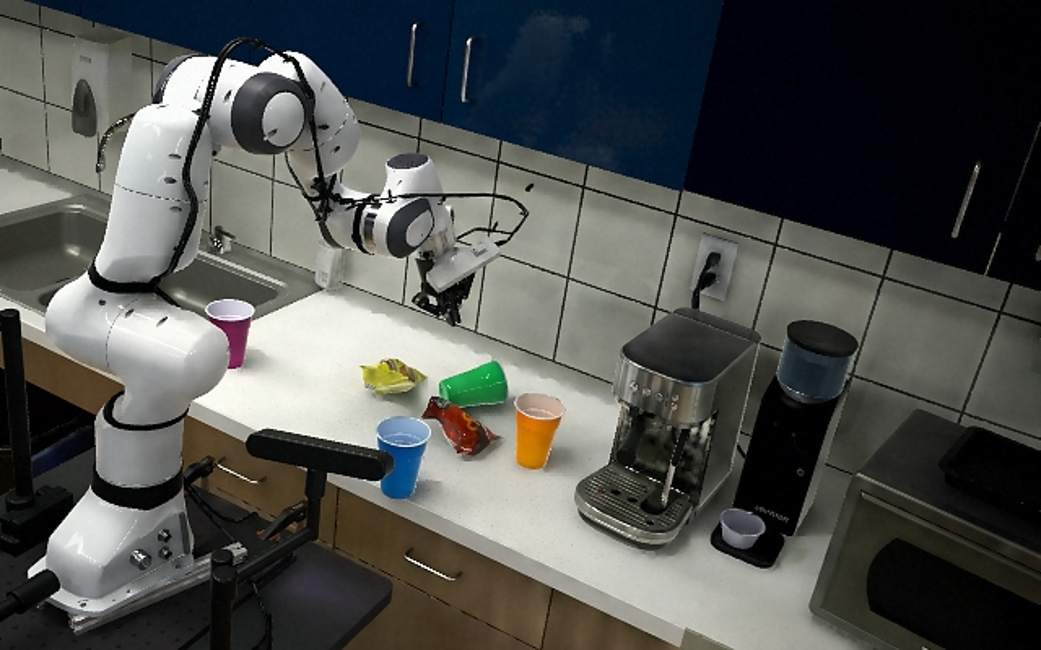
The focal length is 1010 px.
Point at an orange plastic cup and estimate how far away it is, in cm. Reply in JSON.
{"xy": [540, 431], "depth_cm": 177.4}
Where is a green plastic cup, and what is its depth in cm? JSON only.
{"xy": [469, 389], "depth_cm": 195.1}
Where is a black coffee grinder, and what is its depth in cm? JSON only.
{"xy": [778, 465], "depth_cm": 170.8}
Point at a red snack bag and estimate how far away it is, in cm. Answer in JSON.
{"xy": [446, 415], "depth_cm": 181.5}
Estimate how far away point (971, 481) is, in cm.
140.5
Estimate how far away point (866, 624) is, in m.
1.49
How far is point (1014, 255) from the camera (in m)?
1.35
